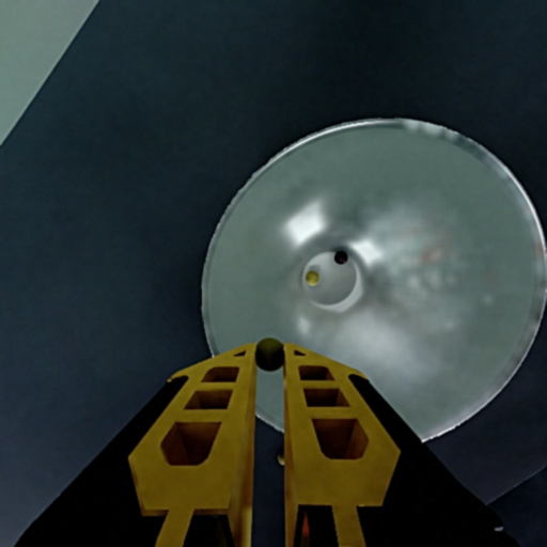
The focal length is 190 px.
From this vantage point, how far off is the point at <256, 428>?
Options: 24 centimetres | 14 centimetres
24 centimetres
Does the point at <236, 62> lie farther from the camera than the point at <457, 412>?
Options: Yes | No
Yes
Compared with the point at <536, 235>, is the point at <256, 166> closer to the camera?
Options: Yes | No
No
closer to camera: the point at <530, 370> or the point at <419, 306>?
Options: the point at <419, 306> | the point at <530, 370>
the point at <419, 306>
